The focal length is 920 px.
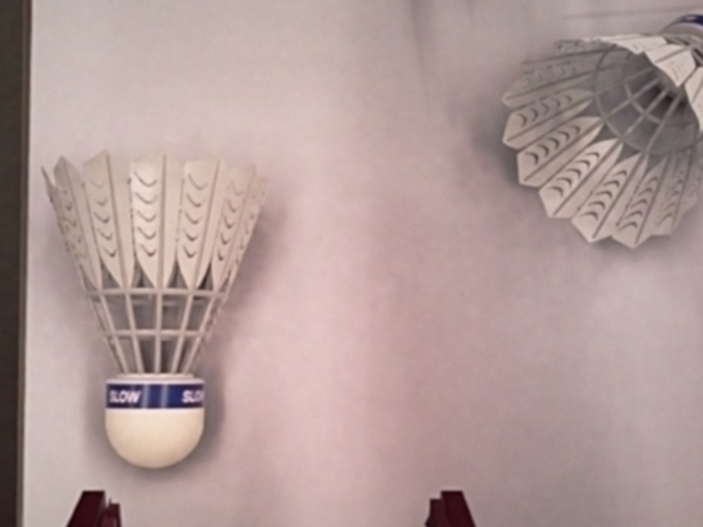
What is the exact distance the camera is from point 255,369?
26.0cm

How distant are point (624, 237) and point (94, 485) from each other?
16.6cm

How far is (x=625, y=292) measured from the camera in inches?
10.85

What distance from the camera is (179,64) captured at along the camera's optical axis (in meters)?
0.30

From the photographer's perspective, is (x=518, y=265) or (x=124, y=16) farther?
(x=124, y=16)

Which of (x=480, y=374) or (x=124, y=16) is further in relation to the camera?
(x=124, y=16)

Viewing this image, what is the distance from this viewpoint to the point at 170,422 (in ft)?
0.75

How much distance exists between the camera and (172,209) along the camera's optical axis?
22.1 centimetres

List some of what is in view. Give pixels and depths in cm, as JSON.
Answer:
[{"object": "white shuttlecock", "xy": [162, 408], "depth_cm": 22.8}]

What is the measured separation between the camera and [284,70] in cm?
29.8

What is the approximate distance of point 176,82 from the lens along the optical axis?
294 mm

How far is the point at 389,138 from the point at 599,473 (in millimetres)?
117

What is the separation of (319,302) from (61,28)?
12.7cm

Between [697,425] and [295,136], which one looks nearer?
[697,425]

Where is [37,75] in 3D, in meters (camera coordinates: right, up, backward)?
(-0.101, 0.060, -0.292)

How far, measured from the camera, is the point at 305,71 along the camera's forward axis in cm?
29.9

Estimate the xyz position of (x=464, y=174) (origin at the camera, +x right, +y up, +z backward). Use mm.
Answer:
(35, 27, -288)

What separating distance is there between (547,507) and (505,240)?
0.08 meters
